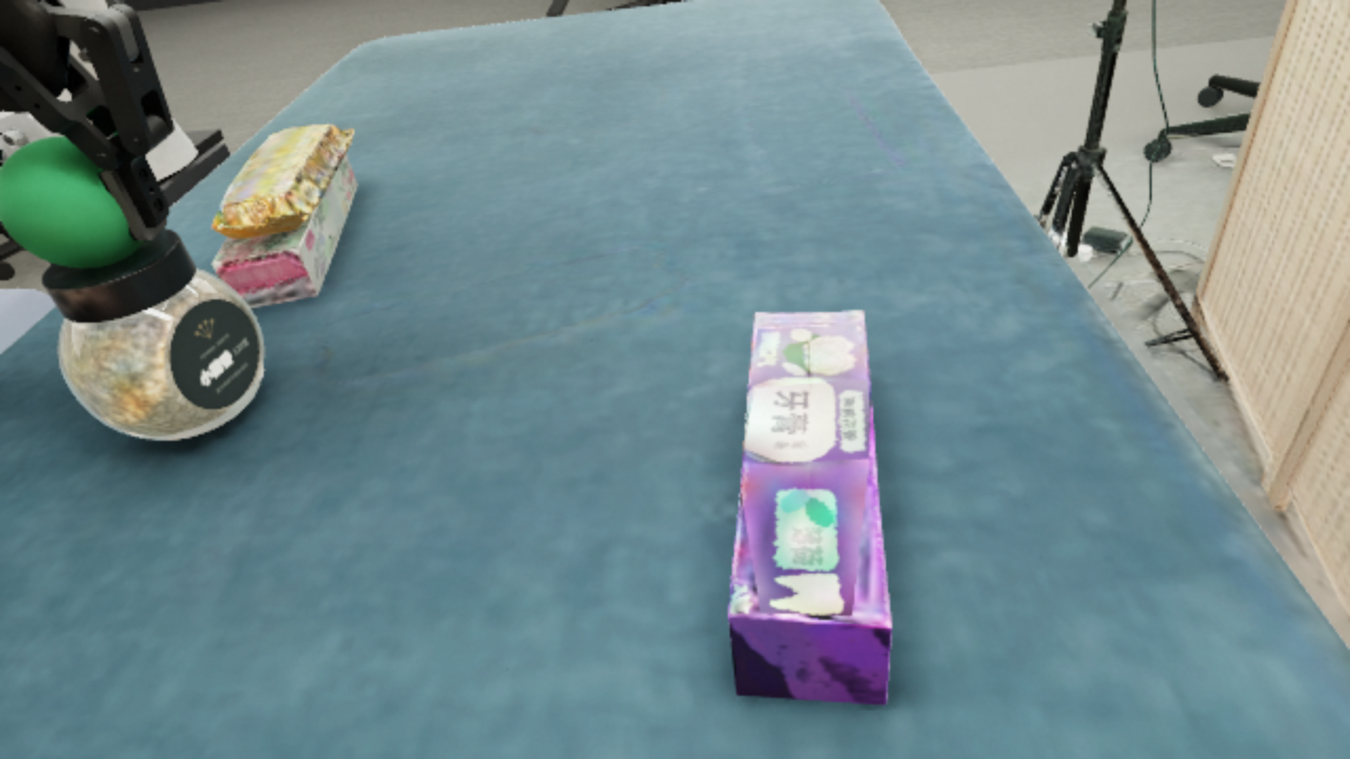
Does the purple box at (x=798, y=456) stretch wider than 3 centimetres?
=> Yes.
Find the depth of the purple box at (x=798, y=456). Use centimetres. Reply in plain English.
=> Looks like 32.7 centimetres.
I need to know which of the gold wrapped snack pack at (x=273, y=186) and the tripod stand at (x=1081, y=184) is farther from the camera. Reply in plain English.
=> Farther: the tripod stand
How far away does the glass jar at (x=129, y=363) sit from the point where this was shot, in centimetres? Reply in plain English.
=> Maybe 40.9 centimetres.
